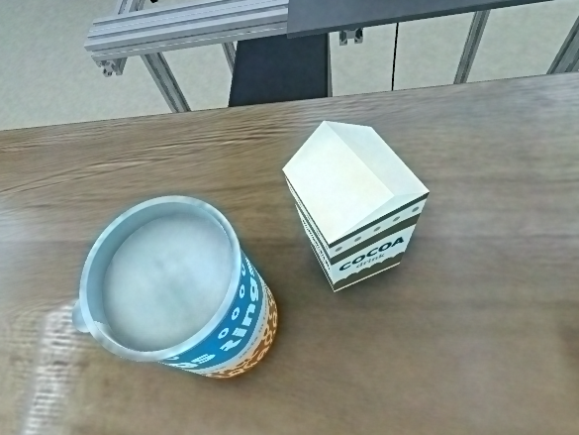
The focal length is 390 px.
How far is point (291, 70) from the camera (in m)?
0.638
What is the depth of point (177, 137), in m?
0.293
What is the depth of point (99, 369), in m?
0.226
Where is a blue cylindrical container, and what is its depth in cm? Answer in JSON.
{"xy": [167, 266], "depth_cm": 16.1}
